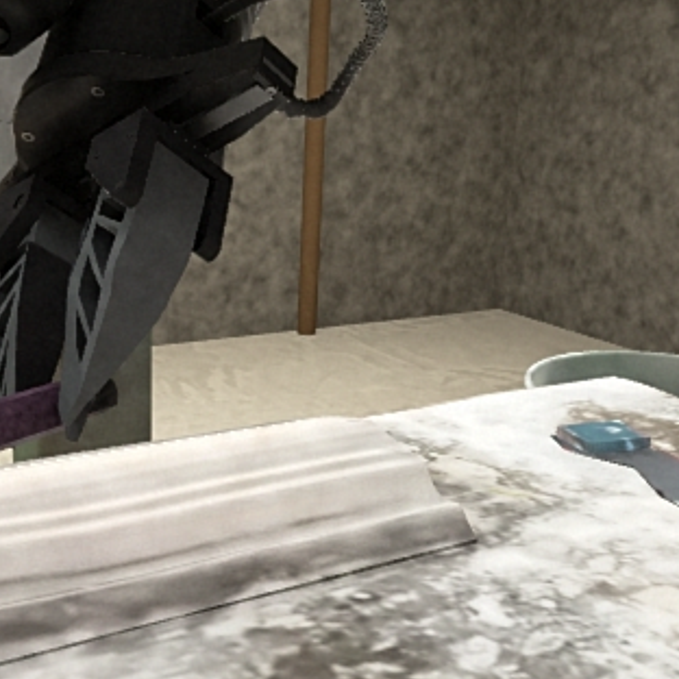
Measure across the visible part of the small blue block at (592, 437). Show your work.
Real size: about 4.6 cm
Endpoints: (564, 440), (645, 433)
Apparent size = sqrt((645 - 564)^2 + (440 - 433)^2) = 81 px
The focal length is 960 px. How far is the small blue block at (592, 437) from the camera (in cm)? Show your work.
Distance from the camera = focal length * real size / apparent size = 960 * 4.6 / 81 = 54.5 cm
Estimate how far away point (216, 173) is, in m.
0.30
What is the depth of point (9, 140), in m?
0.69
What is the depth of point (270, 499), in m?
0.42
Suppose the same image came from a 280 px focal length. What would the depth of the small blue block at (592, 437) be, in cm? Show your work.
Distance from the camera = focal length * real size / apparent size = 280 * 4.6 / 81 = 15.9 cm
